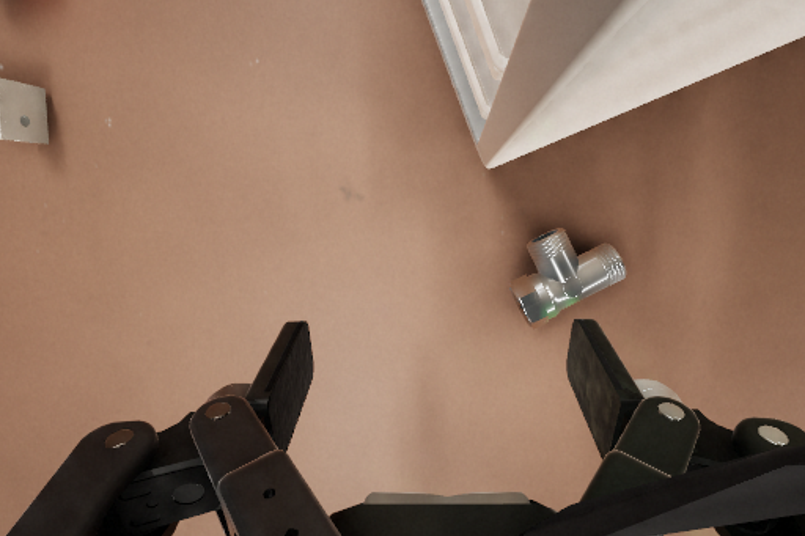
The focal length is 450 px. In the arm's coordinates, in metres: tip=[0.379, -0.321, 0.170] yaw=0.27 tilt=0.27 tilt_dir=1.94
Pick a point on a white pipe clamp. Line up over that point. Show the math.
White pipe clamp: pixel (2, 109)
Spot straight below the gripper: (441, 272)
Offset right in the image ~ -0.207 m
Offset up in the image ~ 0.083 m
Image right, in the arm's axes = (cos(yaw), sin(yaw)) = (cos(0.27), sin(0.27)) = (0.964, 0.267)
Image up, in the arm's axes = (-sin(yaw), cos(yaw)) = (-0.267, 0.964)
Move = offset right * image right + offset up * image up = -0.207 * (0.964, 0.267) + 0.083 * (-0.267, 0.964) = (-0.222, 0.025) m
Goal = tip + move = (0.379, -0.321) + (-0.222, 0.025) = (0.157, -0.296) m
Length of the move = sqrt((-0.222)**2 + 0.025**2) = 0.223 m
Lined up already (within 0.02 m)? 0.223 >= 0.02, so no
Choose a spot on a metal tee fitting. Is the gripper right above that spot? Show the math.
Metal tee fitting: pixel (573, 283)
Spot straight below the gripper: (441, 272)
Offset right in the image ~ 0.065 m
Offset up in the image ~ -0.001 m
Image right, in the arm's axes = (cos(yaw), sin(yaw)) = (cos(0.27), sin(0.27)) = (0.964, 0.267)
Image up, in the arm's axes = (-sin(yaw), cos(yaw)) = (-0.267, 0.964)
Move = offset right * image right + offset up * image up = 0.065 * (0.964, 0.267) + (-0.001) * (-0.267, 0.964) = (0.063, 0.016) m
Goal = tip + move = (0.379, -0.321) + (0.063, 0.016) = (0.442, -0.305) m
Length of the move = sqrt(0.063**2 + 0.016**2) = 0.065 m
Lined up (within 0.02 m)? 0.065 >= 0.02, so no
